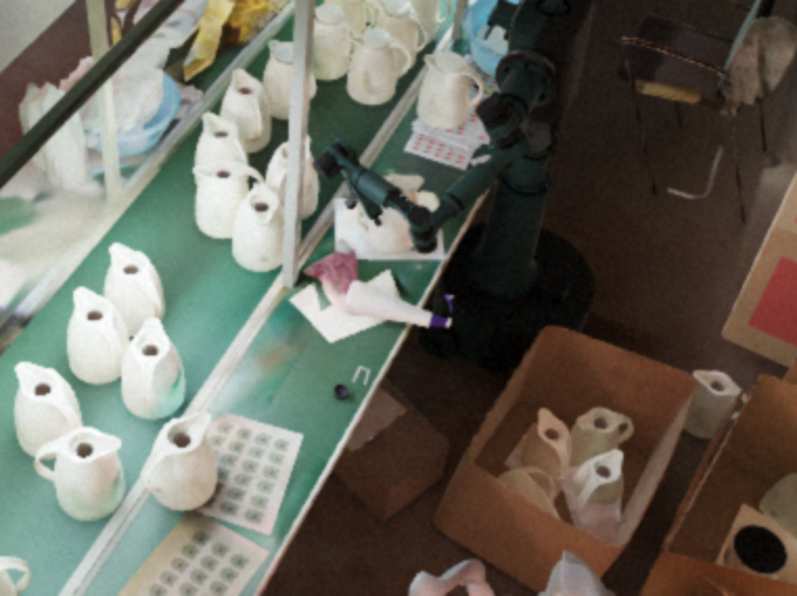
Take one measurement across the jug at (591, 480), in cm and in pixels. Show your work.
Physical span ≈ 14.3 cm
Edge pixels: (573, 480), (622, 480)
Span in the image = 622 − 573 = 49 px
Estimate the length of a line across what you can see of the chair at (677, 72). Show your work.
Physical span ≈ 52.6 cm
Edge pixels: (623, 57), (767, 98)
Span in the image = √((767 − 623)² + (98 − 57)²) = 150 px
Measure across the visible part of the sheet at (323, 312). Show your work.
Physical span ≈ 20.4 cm
Edge pixels: (292, 296), (359, 332)
Span in the image = √((359 − 292)² + (332 − 296)²) = 76 px
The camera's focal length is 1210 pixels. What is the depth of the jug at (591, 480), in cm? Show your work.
Distance = focal length × physical span / span in the image = 1210 × 14.3 / 49 = 353.1 cm
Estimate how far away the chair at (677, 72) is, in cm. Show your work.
Distance = focal length × physical span / span in the image = 1210 × 52.6 / 150 = 424.3 cm
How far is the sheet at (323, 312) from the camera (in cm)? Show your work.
Distance = focal length × physical span / span in the image = 1210 × 20.4 / 76 = 324.8 cm
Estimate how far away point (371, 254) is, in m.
3.29
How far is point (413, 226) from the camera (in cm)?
284.3
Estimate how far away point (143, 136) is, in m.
3.39
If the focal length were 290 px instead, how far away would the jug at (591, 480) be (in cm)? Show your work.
Distance = focal length × physical span / span in the image = 290 × 14.3 / 49 = 84.6 cm
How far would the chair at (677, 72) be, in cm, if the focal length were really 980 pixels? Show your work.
Distance = focal length × physical span / span in the image = 980 × 52.6 / 150 = 343.7 cm
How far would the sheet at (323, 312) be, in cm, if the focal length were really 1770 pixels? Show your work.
Distance = focal length × physical span / span in the image = 1770 × 20.4 / 76 = 475.1 cm
